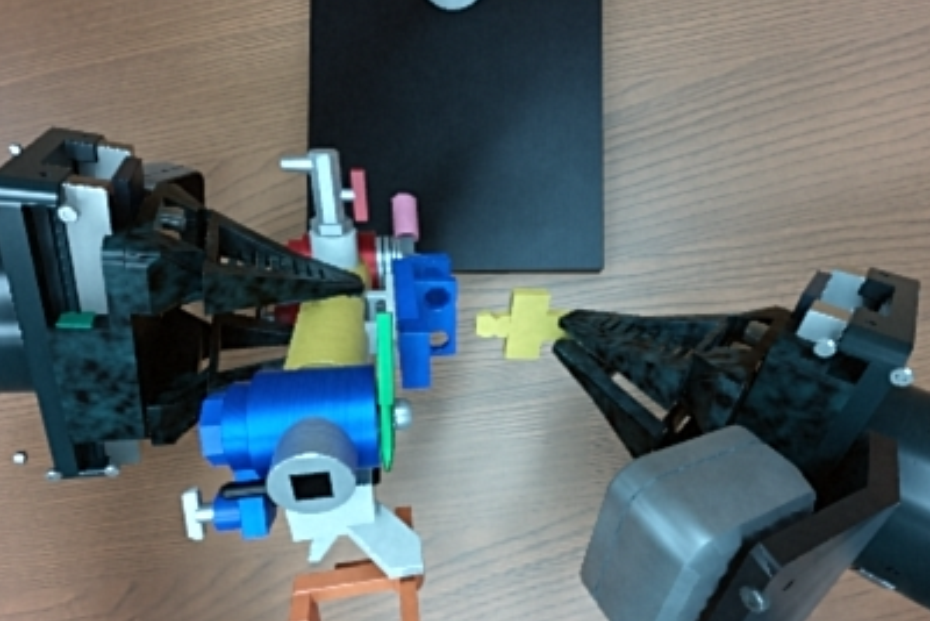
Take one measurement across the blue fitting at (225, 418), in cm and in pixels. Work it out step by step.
Physical span ≈ 2.3 cm
Edges: (223, 390), (231, 469)
Span in pixels = √((231 - 223)² + (469 - 390)²) = 79 px
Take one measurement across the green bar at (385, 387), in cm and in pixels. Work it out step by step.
Physical span ≈ 4.7 cm
Edges: (384, 312), (388, 471)
Span in pixels = √((388 - 384)² + (471 - 312)²) = 159 px
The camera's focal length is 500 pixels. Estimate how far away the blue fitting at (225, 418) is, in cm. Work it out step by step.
Distance from the camera = focal length × physical span / span in pixels = 500 × 2.3 / 79 = 14.6 cm
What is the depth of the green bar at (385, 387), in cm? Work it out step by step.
Distance from the camera = focal length × physical span / span in pixels = 500 × 4.7 / 159 = 14.8 cm
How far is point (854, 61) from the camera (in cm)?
33.7
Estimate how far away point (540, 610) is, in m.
0.335
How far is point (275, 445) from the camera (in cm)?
13.5
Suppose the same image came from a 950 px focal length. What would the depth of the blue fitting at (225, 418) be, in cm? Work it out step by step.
Distance from the camera = focal length × physical span / span in pixels = 950 × 2.3 / 79 = 27.7 cm
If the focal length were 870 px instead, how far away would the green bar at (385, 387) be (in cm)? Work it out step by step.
Distance from the camera = focal length × physical span / span in pixels = 870 × 4.7 / 159 = 25.7 cm
